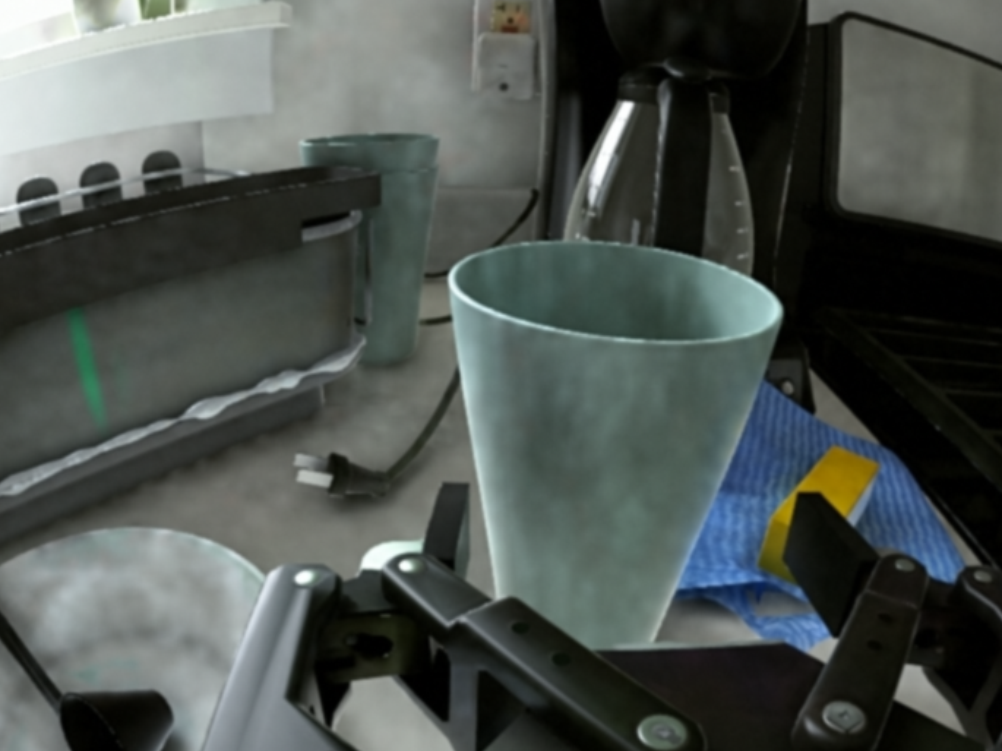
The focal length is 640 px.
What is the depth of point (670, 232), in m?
0.281
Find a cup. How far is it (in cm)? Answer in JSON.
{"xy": [610, 458], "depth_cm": 14.4}
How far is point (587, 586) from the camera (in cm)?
17.2
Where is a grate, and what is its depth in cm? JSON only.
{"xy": [882, 331], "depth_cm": 42.4}
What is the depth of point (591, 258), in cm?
20.4
